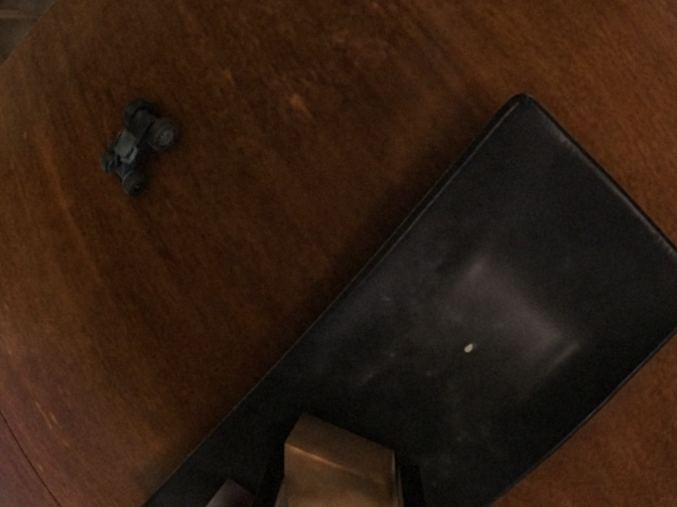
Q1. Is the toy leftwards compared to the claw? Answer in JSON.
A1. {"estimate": true}

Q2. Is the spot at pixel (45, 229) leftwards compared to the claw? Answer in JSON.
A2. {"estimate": true}

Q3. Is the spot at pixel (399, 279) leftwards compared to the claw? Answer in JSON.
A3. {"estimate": false}

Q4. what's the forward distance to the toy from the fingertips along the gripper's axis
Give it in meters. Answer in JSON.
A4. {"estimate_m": 0.024}

